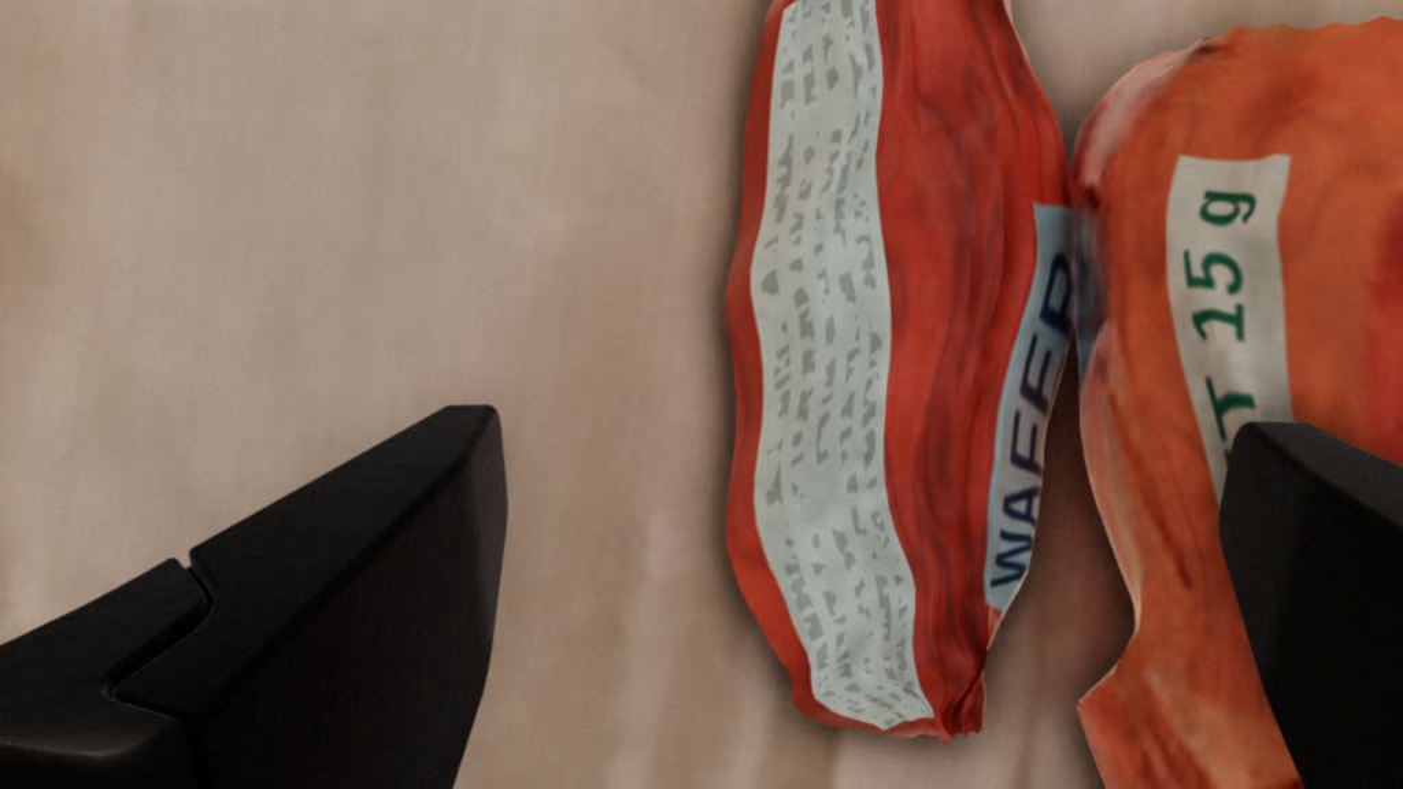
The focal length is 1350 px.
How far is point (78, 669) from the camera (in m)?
0.063
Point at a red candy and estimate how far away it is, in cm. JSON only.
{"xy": [873, 621], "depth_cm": 13.8}
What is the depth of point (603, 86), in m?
0.152
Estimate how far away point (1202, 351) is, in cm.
12.0
